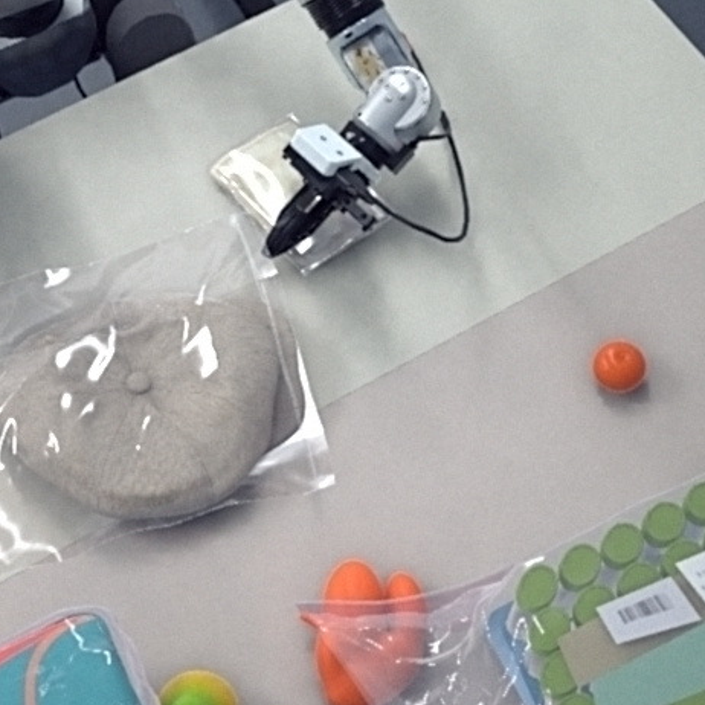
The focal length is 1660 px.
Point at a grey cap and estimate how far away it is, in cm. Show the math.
Pixel: (174, 487)
Opposite edges: (107, 500), (195, 488)
Apparent span = sqrt((195 - 107)^2 + (500 - 488)^2) = 89 px
Actual span ≈ 7.3 cm
Depth = focal length * actual span / apparent span = 1660 * 7.3 / 89 = 136.2 cm
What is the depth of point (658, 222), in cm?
149.8
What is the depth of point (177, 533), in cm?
140.5
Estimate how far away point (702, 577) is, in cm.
122.5
